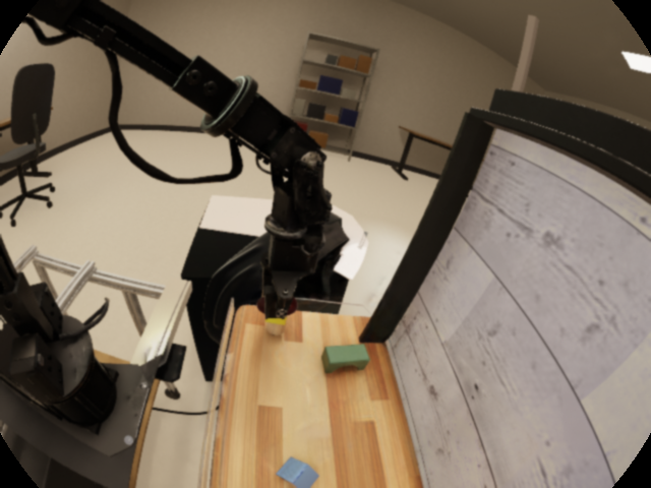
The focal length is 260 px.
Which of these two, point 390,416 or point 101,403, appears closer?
point 101,403

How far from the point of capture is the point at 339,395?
1.005ft

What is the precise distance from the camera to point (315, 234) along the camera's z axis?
0.238 m

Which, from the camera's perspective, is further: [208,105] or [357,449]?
[357,449]

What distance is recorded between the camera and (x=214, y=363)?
0.683 meters

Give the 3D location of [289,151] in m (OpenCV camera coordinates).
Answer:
(-0.026, -0.067, 0.180)

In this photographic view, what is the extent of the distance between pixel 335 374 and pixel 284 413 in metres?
0.094

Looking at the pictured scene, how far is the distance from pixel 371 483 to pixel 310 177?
13.18 inches

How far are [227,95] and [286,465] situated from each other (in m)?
0.343

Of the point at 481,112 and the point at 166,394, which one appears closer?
the point at 481,112

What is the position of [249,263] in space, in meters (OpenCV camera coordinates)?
(-0.159, 0.042, 0.529)

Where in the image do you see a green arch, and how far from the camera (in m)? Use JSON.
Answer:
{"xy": [330, 353], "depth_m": 0.331}

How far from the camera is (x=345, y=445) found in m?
0.246

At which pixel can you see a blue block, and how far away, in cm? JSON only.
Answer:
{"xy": [301, 478], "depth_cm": 19.2}

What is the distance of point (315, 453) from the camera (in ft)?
0.759

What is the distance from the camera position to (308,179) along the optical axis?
0.647 ft

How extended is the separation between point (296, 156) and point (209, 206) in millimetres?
653

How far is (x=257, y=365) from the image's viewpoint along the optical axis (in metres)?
0.319

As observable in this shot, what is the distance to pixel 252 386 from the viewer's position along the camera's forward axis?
290 millimetres
